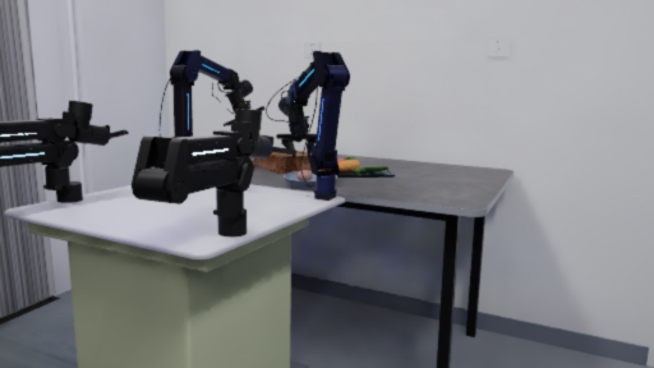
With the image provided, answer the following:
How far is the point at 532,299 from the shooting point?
224.2cm

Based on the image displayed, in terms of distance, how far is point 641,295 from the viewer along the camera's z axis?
2.048 meters

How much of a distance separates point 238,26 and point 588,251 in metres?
1.978

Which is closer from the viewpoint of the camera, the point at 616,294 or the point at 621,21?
the point at 621,21

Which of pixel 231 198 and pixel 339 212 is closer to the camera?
pixel 231 198

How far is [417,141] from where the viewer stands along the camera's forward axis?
2356mm

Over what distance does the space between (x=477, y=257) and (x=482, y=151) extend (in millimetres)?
460

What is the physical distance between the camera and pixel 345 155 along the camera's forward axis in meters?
2.522

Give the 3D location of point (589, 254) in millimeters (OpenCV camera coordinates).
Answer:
(1079, 291, 2109)

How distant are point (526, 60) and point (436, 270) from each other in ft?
3.318

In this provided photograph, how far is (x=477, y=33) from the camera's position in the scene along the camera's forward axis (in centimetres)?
216.3

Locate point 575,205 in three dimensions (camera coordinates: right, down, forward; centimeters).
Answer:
(101.8, 8.6, 210.2)

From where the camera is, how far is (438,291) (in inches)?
95.66

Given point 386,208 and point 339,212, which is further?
point 339,212

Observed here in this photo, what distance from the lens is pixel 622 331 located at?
6.892ft

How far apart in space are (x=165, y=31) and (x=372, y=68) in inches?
50.41

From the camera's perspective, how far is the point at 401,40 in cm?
231.1
